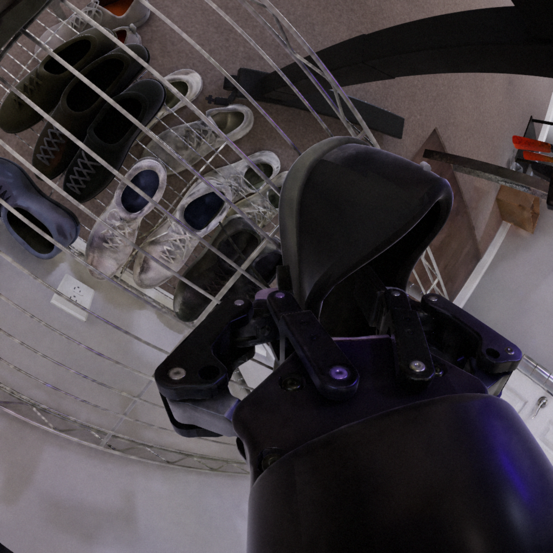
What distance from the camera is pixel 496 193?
141.1cm

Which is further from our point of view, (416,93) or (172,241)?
(416,93)

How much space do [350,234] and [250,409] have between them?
9.3cm

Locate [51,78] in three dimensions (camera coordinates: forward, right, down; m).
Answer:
(0.269, -0.372, -0.327)

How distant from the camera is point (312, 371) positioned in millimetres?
77

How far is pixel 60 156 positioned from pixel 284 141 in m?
0.593

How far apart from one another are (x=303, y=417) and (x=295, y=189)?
0.134 m

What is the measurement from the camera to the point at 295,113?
72.4cm

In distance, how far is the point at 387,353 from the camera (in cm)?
9.1

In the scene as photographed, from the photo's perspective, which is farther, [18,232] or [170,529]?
[18,232]

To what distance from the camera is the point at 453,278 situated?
1.518 m

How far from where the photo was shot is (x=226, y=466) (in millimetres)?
368

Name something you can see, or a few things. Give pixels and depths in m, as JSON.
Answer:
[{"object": "wire shoe rack", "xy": [242, 268], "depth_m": 0.208}]

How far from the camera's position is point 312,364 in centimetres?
7.8

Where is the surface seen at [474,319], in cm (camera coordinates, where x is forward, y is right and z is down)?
(10.2, 8.8, 1.9)

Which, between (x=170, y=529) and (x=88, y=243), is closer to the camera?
(x=170, y=529)

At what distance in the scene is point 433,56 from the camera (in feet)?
0.717

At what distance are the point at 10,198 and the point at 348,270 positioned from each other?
21.52 inches
